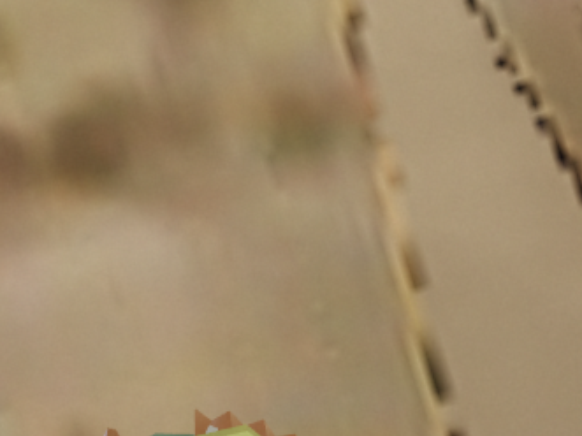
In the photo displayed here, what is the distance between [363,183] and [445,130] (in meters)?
0.013

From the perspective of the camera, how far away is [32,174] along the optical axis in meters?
0.171

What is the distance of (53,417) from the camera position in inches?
6.78

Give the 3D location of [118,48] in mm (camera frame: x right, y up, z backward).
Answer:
(-22, 22, -171)

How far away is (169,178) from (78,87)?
1.7cm

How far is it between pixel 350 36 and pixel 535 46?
0.079 feet

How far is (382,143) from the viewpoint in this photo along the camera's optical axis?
0.573 ft

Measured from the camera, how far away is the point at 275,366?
17.4 cm

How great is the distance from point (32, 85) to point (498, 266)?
0.214ft

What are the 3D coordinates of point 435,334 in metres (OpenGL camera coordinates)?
(0.019, -0.015, -0.176)

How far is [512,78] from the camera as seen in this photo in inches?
6.92

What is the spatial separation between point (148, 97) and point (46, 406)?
42mm

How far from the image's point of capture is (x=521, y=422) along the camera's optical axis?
0.178 meters

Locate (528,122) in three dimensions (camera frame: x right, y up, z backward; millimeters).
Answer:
(31, 12, -176)

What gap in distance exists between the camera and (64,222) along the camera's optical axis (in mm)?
171

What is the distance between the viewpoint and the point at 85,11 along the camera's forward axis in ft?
0.559

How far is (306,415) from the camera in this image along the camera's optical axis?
6.89 inches
